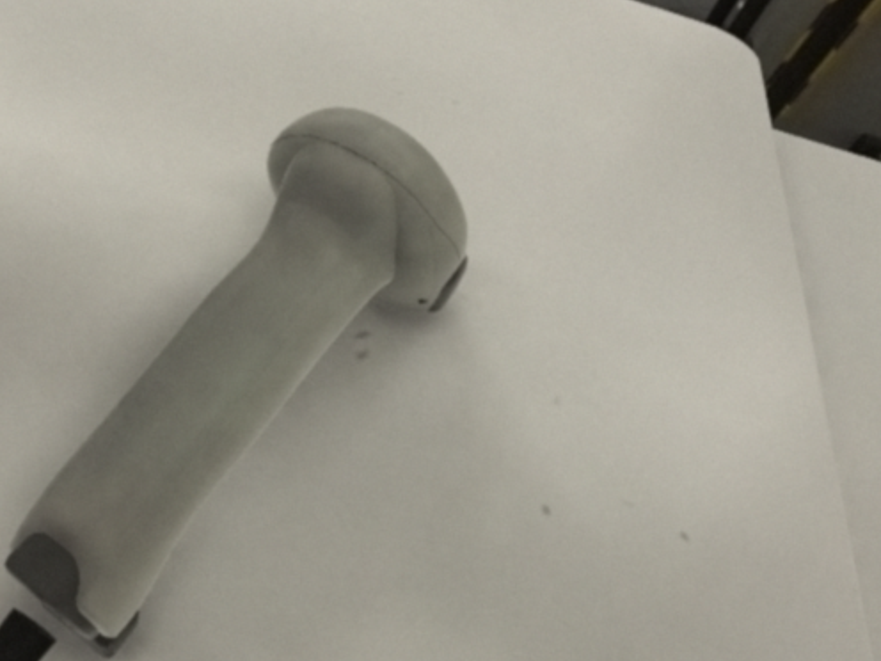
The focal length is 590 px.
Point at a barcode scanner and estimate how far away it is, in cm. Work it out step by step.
Position in the image: (215, 390)
Edge pixels: (19, 582), (426, 151)
Size in pixels = √((426 − 19)² + (582 − 151)²) = 593 px
Actual size ≈ 12.5 cm
Distance = focal length × actual size ÷ size in pixels = 590 × 12.5 ÷ 593 = 12.4 cm
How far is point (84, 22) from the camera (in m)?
0.315
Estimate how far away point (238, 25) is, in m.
0.337
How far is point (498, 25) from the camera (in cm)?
38.7
